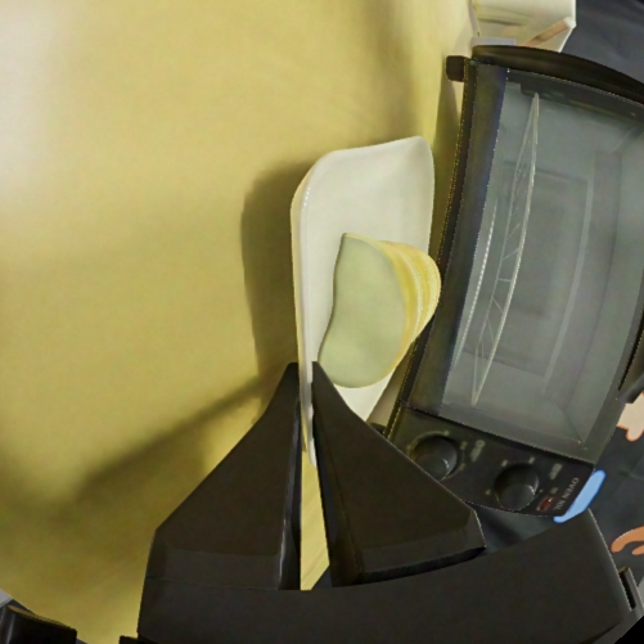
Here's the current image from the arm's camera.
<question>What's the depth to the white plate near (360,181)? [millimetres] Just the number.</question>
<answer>102</answer>
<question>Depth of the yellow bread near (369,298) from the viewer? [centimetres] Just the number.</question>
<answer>10.9</answer>
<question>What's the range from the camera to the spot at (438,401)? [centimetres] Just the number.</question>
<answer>23.3</answer>
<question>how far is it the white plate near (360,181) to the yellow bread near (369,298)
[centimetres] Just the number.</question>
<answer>4.0</answer>
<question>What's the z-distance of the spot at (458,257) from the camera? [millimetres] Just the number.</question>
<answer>214</answer>
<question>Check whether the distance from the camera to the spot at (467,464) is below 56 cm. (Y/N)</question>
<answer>Y</answer>
